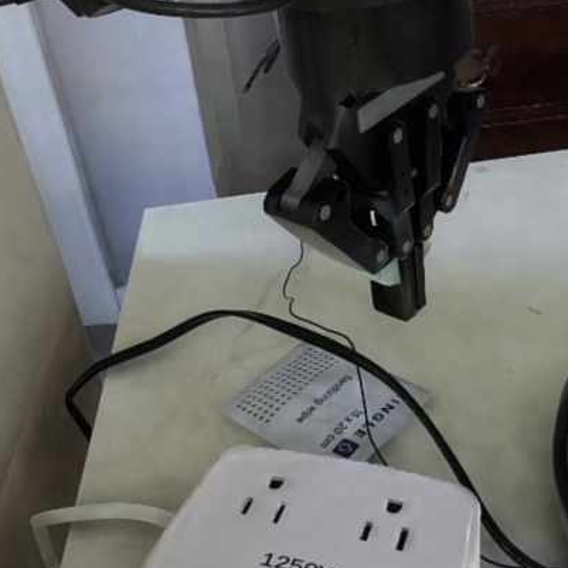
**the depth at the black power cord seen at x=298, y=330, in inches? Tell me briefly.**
Maybe 14.3 inches.

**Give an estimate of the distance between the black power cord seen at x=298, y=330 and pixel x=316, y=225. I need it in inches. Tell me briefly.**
The distance is about 3.1 inches.

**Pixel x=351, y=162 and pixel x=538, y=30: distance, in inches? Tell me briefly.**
Looks like 34.6 inches.

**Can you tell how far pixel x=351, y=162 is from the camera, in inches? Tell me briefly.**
12.1 inches or so.

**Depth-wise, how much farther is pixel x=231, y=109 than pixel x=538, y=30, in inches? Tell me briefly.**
It's 21.9 inches deeper.

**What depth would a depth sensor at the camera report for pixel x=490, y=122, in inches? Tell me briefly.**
It's about 44.9 inches away.

